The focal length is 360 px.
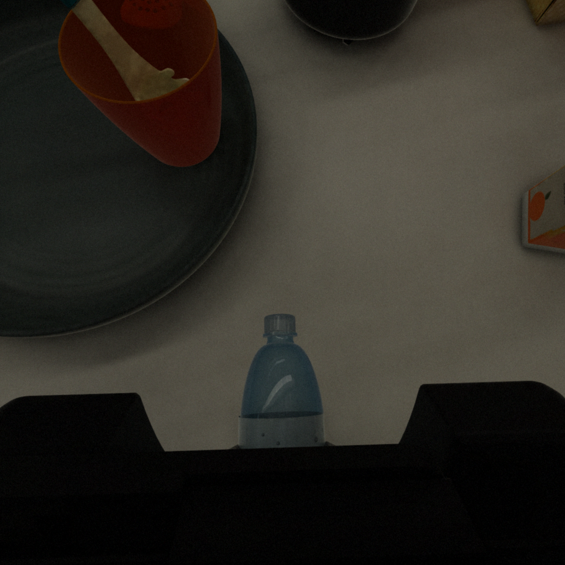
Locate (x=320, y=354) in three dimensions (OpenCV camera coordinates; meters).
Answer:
(0.024, 0.045, 0.225)

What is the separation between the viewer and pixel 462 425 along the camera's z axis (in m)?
0.045

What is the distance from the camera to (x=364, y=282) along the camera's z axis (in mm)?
236

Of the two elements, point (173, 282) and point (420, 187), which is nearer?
point (173, 282)

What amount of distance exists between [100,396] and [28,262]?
0.227 metres

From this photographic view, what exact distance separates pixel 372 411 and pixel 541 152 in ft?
0.732

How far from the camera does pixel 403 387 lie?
22.1 cm

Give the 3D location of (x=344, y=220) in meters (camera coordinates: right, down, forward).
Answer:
(0.043, -0.043, 0.246)

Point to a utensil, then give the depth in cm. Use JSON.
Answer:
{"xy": [141, 76], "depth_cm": 21.1}

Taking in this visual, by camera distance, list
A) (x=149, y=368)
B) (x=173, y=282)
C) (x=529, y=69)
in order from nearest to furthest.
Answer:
(x=173, y=282)
(x=149, y=368)
(x=529, y=69)

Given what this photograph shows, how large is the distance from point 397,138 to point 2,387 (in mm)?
311

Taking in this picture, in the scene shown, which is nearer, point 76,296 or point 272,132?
point 76,296

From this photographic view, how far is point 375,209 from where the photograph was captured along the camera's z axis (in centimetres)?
24.8

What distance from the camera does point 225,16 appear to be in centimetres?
28.5

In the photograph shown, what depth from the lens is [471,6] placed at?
0.947ft

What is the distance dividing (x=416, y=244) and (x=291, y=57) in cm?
17.5

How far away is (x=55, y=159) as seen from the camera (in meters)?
0.247

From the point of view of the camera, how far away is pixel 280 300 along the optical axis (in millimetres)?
233
